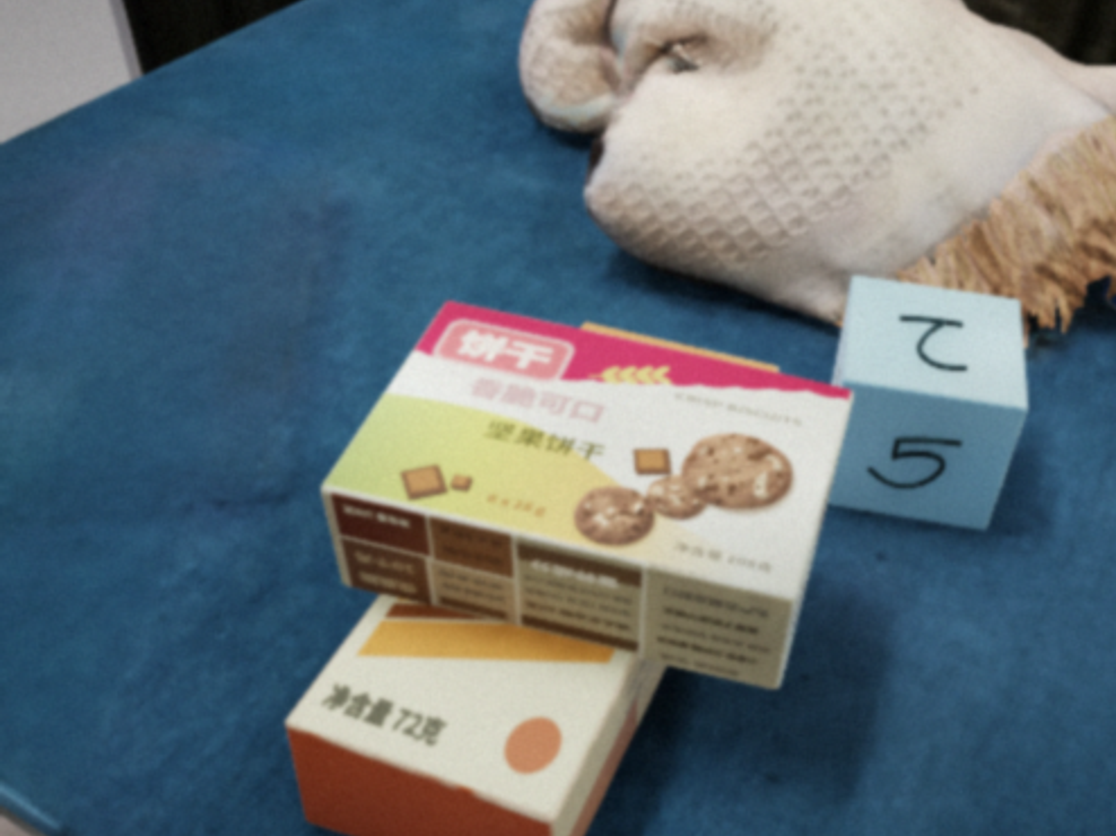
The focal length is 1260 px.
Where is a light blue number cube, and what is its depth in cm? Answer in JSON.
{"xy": [958, 423], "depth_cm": 48.6}
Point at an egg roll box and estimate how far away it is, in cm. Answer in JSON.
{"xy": [416, 701], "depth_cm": 38.6}
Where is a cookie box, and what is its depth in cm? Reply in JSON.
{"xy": [669, 543], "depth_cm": 37.8}
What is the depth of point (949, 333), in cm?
50.4
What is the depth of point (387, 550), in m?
0.397
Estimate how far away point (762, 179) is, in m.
0.591
